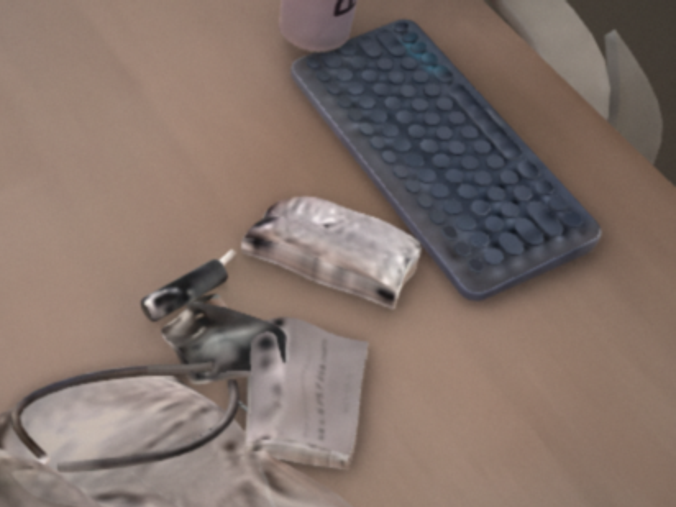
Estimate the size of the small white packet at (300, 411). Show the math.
Real size: about 10.0 cm
Opposite edges: (294, 462), (312, 325)
Size in pixels = sqrt((312 - 294)^2 + (462 - 325)^2) = 138 px
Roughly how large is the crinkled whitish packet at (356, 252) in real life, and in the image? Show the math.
Real size: about 12.1 cm
Opposite edges: (261, 219), (413, 273)
Size in pixels = sqrt((413 - 261)^2 + (273 - 219)^2) = 161 px
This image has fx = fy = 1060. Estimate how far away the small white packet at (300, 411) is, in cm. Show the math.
Depth = focal length * real size / size in pixels = 1060 * 10.0 / 138 = 76.8 cm
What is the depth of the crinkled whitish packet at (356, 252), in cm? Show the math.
Depth = focal length * real size / size in pixels = 1060 * 12.1 / 161 = 79.7 cm
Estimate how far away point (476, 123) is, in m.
0.88
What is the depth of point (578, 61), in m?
1.02
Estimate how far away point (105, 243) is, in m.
0.81
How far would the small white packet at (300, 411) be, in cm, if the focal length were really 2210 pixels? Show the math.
Depth = focal length * real size / size in pixels = 2210 * 10.0 / 138 = 160.1 cm
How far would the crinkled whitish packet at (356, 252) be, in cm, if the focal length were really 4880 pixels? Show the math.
Depth = focal length * real size / size in pixels = 4880 * 12.1 / 161 = 366.8 cm
